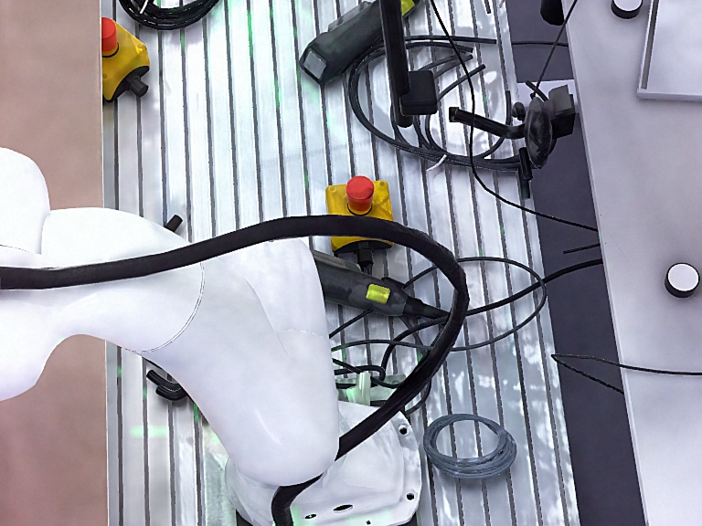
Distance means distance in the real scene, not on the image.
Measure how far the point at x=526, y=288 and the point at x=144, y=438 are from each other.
about 0.50 m

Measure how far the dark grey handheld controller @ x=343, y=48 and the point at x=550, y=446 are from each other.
about 0.59 m

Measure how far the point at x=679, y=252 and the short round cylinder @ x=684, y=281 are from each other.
about 0.05 m

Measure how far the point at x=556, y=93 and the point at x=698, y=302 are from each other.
about 0.31 m

